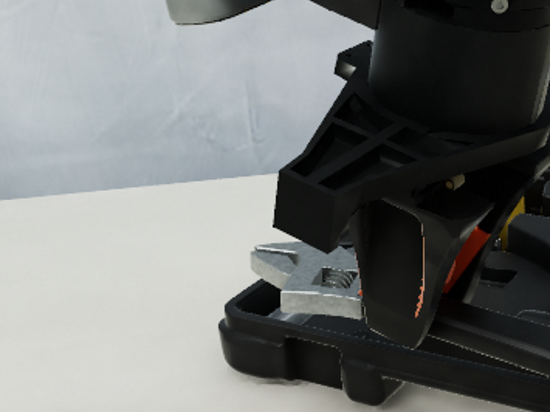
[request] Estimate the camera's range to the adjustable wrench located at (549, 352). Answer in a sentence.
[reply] In camera coordinates, the adjustable wrench located at (549, 352) has a depth of 16.1 in.
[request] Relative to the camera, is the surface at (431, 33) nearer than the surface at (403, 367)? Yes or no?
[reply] Yes
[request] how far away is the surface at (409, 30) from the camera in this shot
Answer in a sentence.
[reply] In camera coordinates, the surface at (409, 30) has a depth of 14.5 in.
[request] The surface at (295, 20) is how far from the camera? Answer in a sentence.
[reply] Relative to the camera, the surface at (295, 20) sits at a depth of 33.0 in.
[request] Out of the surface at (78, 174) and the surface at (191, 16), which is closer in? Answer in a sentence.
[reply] From the camera's viewpoint, the closer of the surface at (78, 174) and the surface at (191, 16) is the surface at (191, 16).
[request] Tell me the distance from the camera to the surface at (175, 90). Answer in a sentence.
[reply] Seen from the camera, the surface at (175, 90) lies at a depth of 34.1 in.
